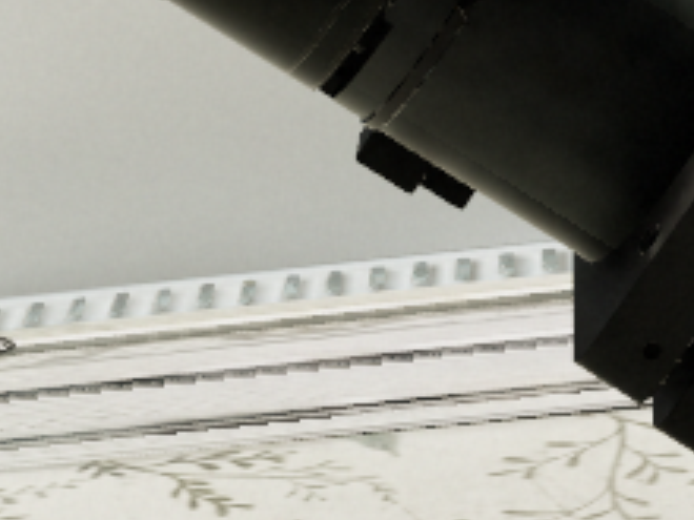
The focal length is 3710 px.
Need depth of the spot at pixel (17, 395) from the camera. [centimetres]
88.9 cm
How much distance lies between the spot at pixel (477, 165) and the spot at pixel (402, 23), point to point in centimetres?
3.0 cm
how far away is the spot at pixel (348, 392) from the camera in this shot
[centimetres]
85.4 cm
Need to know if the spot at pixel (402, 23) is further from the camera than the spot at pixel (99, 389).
no
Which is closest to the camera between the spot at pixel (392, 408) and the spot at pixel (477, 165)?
the spot at pixel (477, 165)
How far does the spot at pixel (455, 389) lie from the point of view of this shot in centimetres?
84.9 cm
